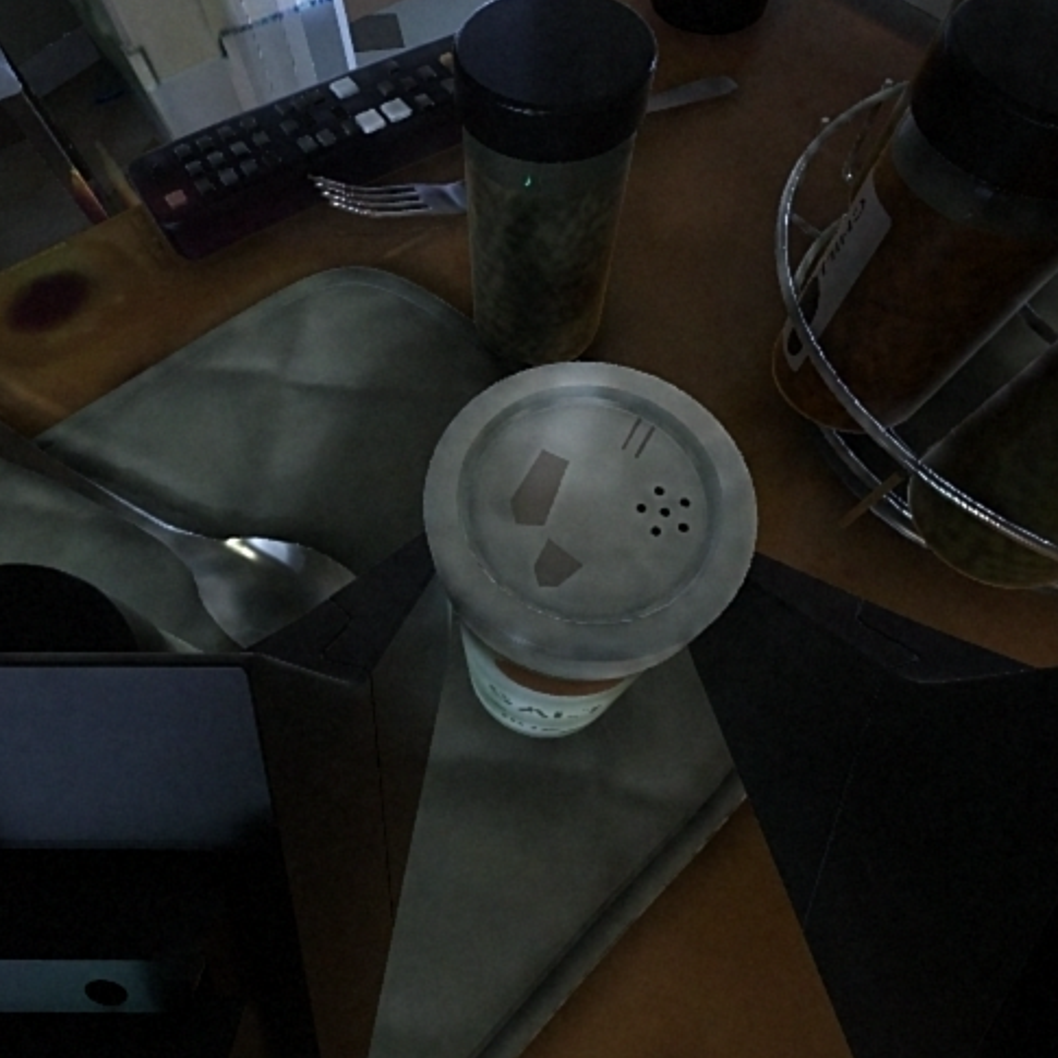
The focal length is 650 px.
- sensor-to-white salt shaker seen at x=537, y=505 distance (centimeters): 8.1
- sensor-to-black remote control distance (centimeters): 24.1
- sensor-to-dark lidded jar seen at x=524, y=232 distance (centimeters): 16.3
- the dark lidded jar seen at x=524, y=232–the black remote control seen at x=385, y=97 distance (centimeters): 12.3
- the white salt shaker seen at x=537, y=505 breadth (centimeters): 4.2
